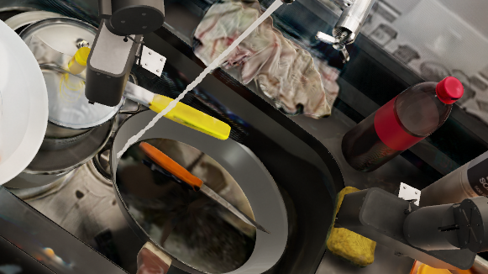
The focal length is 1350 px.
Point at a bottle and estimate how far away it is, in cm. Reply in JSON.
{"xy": [385, 139], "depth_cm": 169.7}
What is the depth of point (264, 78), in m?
1.741
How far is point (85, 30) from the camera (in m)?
1.689
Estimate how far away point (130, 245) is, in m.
1.776
